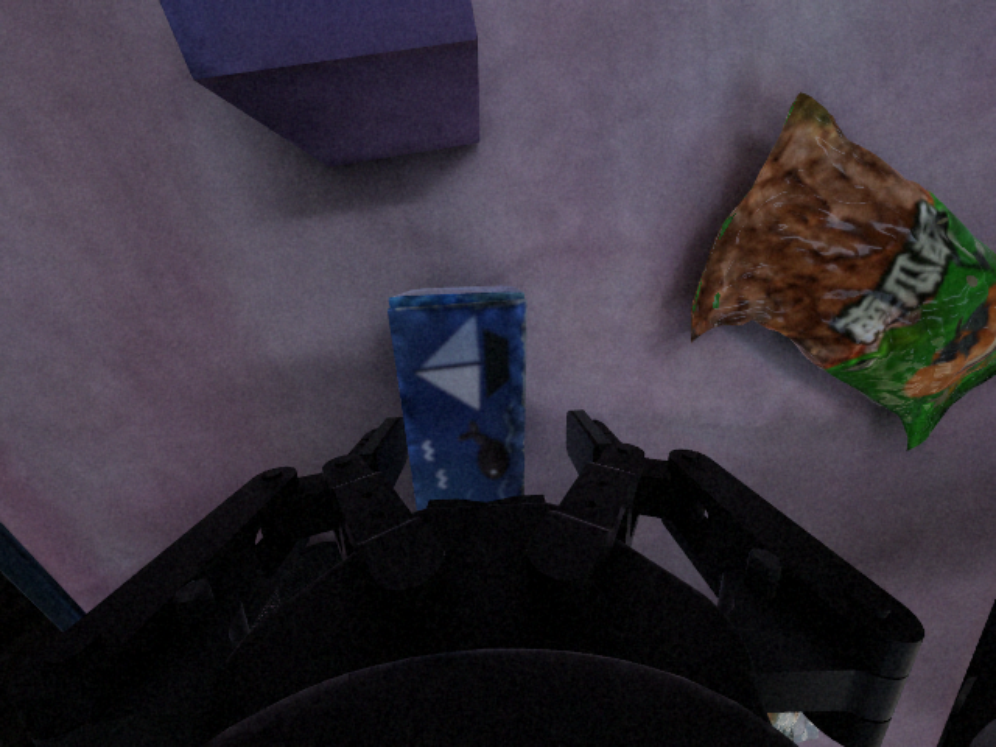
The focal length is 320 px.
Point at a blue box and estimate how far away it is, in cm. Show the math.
Position in the image: (436, 374)
Endpoints: (401, 401), (525, 386)
Size in the image = √((525 - 401)² + (401 - 386)²) = 125 px
True size ≈ 4.7 cm
Distance from the camera = focal length × true size / size in the image = 320 × 4.7 / 125 = 12.0 cm
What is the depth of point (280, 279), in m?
0.16
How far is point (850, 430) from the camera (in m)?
0.20
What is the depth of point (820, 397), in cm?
19.4
